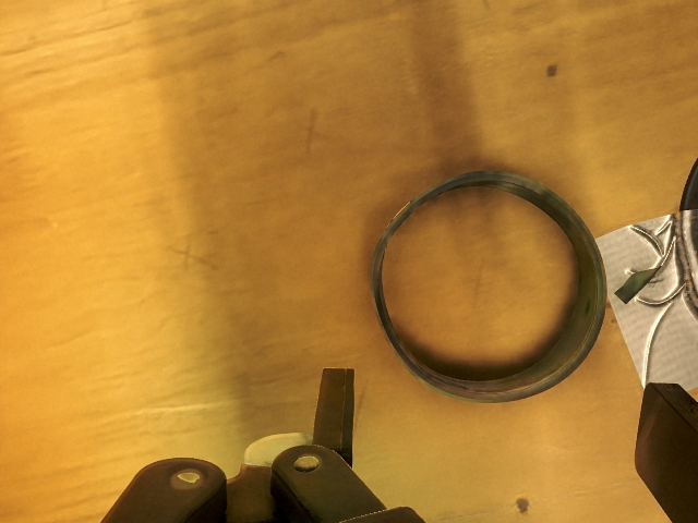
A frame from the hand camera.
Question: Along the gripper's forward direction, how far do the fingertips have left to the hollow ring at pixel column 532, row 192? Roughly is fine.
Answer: 4 inches

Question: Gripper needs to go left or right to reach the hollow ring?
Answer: right

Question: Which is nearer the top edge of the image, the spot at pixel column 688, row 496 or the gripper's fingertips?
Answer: the gripper's fingertips

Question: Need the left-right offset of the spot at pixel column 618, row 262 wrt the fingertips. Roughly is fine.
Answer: 3 inches to the right

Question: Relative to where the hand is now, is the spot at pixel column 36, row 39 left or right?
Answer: left

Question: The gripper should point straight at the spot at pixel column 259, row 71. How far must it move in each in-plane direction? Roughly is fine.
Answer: 3 inches to the left; 3 inches up

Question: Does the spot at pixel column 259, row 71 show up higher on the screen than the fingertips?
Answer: yes

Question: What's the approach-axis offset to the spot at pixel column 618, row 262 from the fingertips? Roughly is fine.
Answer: 4 inches

